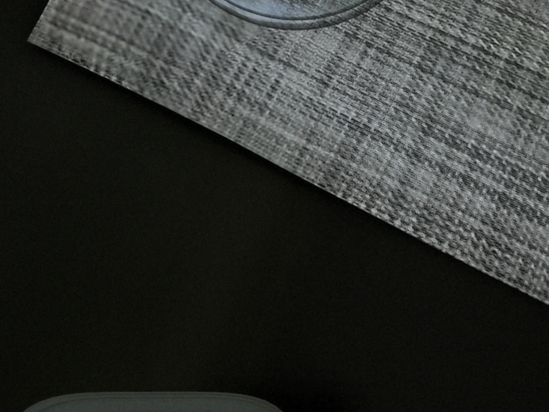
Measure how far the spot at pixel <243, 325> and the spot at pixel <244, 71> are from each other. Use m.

It's about 0.087 m.

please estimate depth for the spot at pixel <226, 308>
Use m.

0.220 m.

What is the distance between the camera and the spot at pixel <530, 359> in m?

0.215 m from the camera.

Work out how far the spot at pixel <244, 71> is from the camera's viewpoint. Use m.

Maybe 0.237 m.

